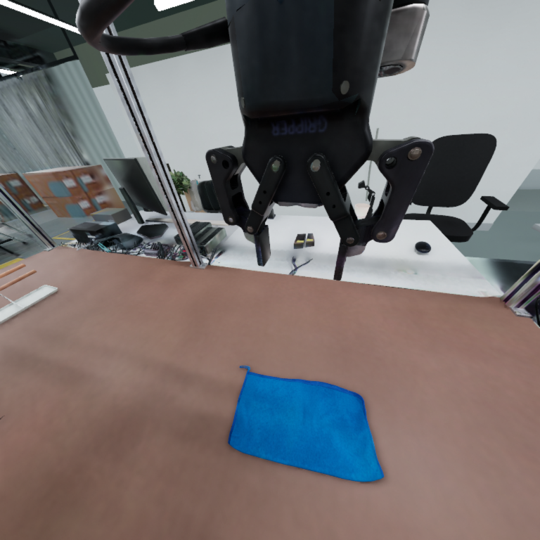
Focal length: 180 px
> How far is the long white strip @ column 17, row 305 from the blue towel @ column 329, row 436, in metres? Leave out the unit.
1.280
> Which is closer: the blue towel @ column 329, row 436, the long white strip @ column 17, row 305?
blue towel
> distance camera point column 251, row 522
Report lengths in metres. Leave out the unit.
0.300
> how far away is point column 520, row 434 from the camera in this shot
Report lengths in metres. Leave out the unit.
0.355
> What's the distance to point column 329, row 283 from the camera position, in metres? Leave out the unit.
0.731
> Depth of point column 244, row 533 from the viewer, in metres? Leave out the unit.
0.292
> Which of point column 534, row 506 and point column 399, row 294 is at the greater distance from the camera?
point column 399, row 294
